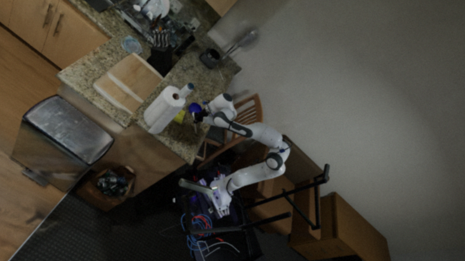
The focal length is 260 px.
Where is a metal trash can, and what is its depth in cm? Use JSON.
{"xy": [41, 139], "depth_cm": 154.4}
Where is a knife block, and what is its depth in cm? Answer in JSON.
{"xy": [163, 61], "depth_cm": 193.6}
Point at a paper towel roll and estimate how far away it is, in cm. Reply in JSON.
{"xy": [167, 112], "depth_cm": 147.8}
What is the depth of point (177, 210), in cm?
250.6
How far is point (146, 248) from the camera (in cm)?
216.0
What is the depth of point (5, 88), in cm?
202.9
